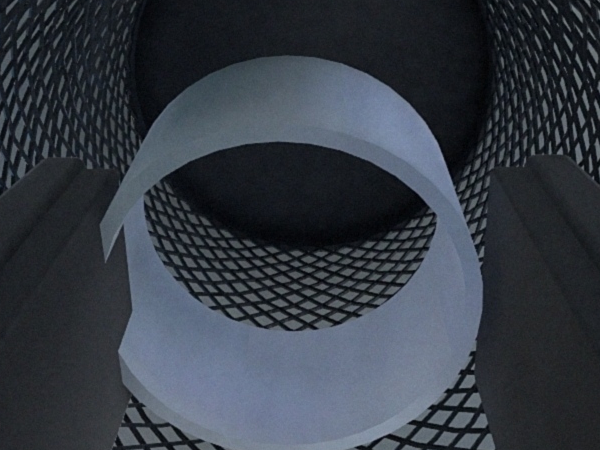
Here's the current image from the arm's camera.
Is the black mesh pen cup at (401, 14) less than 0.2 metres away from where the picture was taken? Yes
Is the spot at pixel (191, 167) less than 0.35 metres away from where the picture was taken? Yes
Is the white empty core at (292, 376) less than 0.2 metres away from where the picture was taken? Yes
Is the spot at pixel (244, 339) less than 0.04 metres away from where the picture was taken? No
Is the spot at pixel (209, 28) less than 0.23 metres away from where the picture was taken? Yes
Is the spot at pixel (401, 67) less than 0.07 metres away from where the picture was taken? No
